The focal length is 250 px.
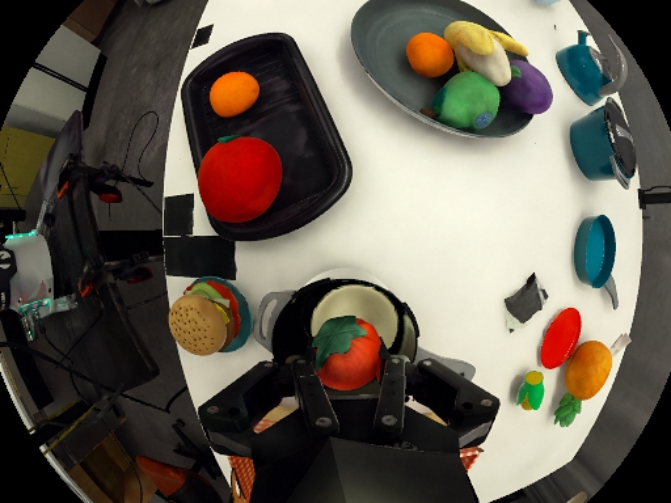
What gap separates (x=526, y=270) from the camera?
0.810ft

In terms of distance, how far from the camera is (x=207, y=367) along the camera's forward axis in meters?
0.270

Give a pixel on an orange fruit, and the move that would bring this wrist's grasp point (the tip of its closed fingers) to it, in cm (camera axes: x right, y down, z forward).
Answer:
(425, 56), offset (8.7, -28.0, 1.1)

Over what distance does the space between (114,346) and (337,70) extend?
0.542 metres

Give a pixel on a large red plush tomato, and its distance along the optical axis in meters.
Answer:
[249, 169], 0.174 meters

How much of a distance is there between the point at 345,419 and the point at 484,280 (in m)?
0.239

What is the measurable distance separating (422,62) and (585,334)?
0.491 meters

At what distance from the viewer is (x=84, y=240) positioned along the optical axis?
26.8 centimetres

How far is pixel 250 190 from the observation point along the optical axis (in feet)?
0.584

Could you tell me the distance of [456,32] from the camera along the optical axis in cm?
16.7

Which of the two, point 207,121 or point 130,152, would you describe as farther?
point 130,152

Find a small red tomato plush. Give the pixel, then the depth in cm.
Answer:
(357,345), 14.6 cm

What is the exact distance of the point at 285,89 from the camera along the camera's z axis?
0.782ft

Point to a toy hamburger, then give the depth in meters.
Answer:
(191, 326), 0.192 meters

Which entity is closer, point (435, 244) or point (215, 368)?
point (435, 244)

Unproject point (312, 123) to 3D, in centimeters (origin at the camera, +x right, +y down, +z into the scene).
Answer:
(-2.5, -13.7, 23.9)

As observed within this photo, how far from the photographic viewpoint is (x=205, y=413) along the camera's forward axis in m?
0.078

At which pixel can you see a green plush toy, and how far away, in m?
(472, 92), 0.180 m

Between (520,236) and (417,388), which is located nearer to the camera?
(417,388)

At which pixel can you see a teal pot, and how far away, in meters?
[594,153], 0.184 meters

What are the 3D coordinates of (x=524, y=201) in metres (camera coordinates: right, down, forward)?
(0.239, -0.064, 0.240)

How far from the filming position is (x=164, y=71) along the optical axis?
3.181ft

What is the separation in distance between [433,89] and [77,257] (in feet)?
1.969
